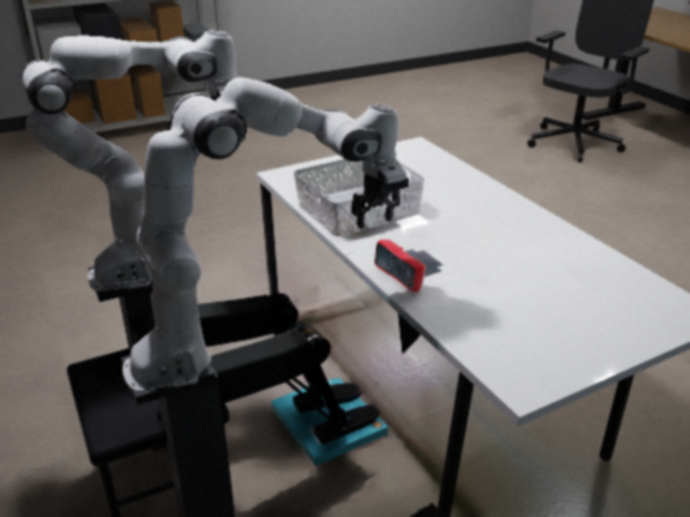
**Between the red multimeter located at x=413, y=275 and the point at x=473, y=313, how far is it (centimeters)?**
20 cm.

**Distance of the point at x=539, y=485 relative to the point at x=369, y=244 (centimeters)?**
100 cm.

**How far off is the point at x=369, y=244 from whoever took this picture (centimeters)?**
231 cm.

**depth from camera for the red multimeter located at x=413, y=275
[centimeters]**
205 cm.

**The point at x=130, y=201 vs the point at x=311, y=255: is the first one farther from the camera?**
No.

